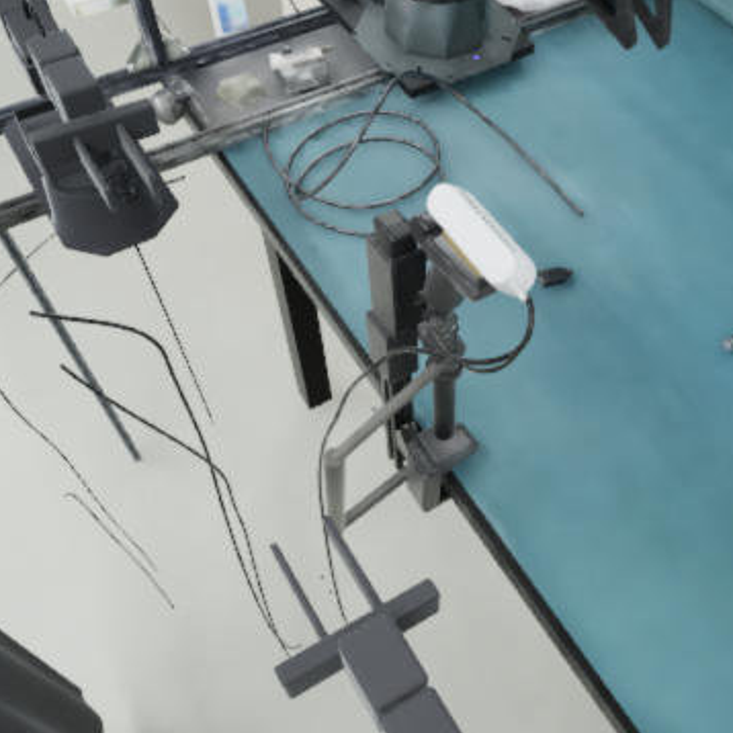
(1) What distance separates the spot at pixel (543, 107) from the camera?
Options: 1939 mm | 6901 mm | 1028 mm | 3658 mm
Solution: 1028 mm
(2) I want to know how far the spot at pixel (297, 662) is from the camera.
Options: 398 mm | 2317 mm | 716 mm | 1288 mm
Solution: 398 mm
(3) distance the spot at pixel (297, 662) and the spot at pixel (697, 299)
Options: 307 mm | 618 mm
Solution: 618 mm
(4) Could you estimate how far the spot at pixel (691, 390) is from the camera?
Options: 354 mm | 770 mm
Solution: 770 mm
(5) Could you estimate how far the spot at pixel (697, 299) is from the camera?
Options: 5645 mm | 2986 mm | 835 mm | 1579 mm
Solution: 835 mm
(6) camera to the spot at pixel (697, 351) distance pls
Options: 797 mm | 450 mm
Solution: 797 mm
